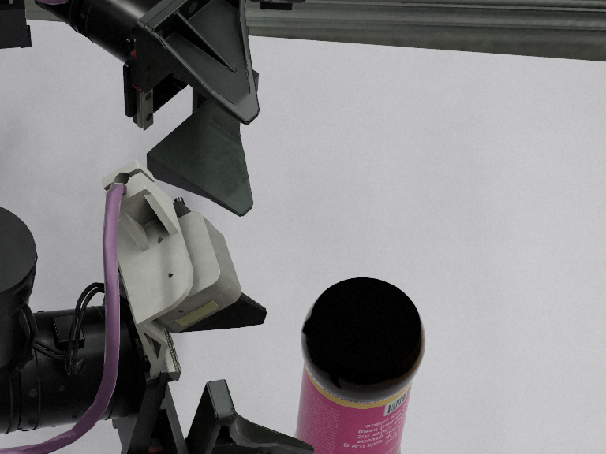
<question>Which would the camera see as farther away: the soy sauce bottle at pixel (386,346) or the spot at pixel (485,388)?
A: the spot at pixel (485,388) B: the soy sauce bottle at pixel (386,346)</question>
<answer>A</answer>
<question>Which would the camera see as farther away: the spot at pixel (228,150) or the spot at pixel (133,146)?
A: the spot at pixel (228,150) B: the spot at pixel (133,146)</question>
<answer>B</answer>
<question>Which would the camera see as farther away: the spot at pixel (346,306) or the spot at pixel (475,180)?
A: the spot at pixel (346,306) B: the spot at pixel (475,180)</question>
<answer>B</answer>
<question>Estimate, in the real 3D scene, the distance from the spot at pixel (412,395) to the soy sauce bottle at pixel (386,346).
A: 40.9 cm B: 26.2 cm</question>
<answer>B</answer>
